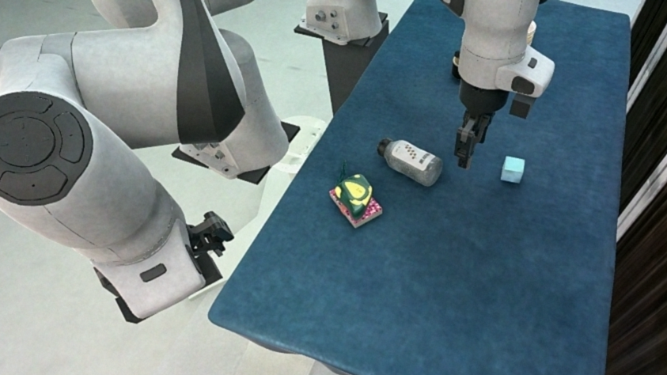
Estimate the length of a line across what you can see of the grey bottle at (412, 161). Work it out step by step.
Real size ≈ 11.7 cm
Edges: (385, 148), (439, 175)
Size in pixels = √((439 − 385)² + (175 − 148)²) = 60 px
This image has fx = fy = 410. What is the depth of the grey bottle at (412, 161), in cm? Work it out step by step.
Depth = focal length × real size / size in pixels = 410 × 11.7 / 60 = 80.0 cm
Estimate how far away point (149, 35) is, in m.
0.321
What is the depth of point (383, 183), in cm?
80.4
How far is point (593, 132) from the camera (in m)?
0.889
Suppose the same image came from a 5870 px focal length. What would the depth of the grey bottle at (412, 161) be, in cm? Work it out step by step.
Depth = focal length × real size / size in pixels = 5870 × 11.7 / 60 = 1144.7 cm
